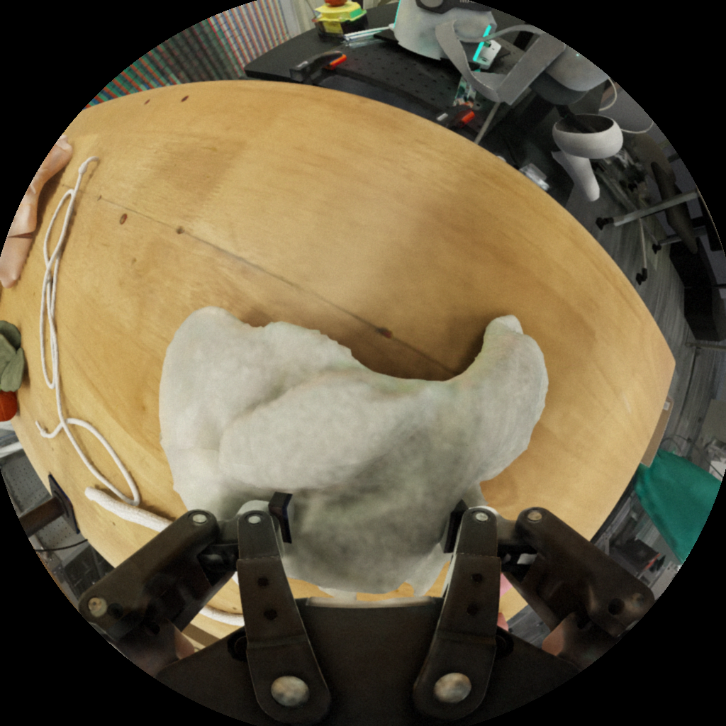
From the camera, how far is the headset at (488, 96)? roughly 6.8 inches
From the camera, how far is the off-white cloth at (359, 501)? roughly 3.4 inches
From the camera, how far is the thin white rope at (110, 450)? roughly 5.3 inches
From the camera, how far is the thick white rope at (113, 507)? roughly 4.8 inches
